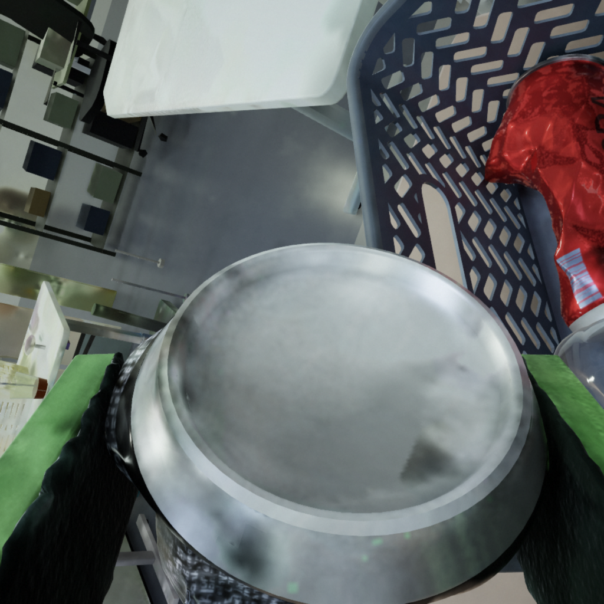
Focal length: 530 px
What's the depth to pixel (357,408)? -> Roughly 6.4 cm.
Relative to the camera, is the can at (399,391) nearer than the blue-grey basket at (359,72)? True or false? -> True
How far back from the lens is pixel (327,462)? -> About 5.7 cm.
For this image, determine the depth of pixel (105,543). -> It's roughly 6.5 cm from the lens.
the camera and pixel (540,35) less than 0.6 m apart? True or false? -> True
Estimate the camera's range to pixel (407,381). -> Looks like 6.7 cm.
